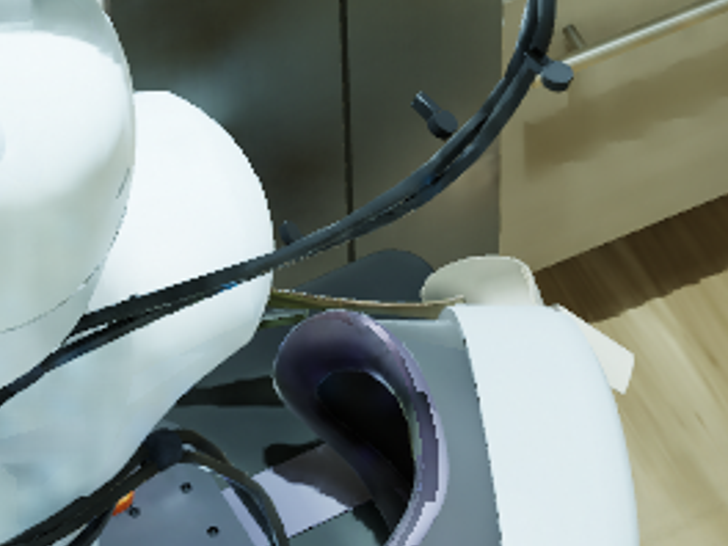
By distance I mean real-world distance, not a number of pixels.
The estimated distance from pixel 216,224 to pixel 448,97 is 0.9 meters.
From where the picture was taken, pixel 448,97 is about 2.4 meters away.
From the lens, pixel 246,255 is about 1.6 meters away.
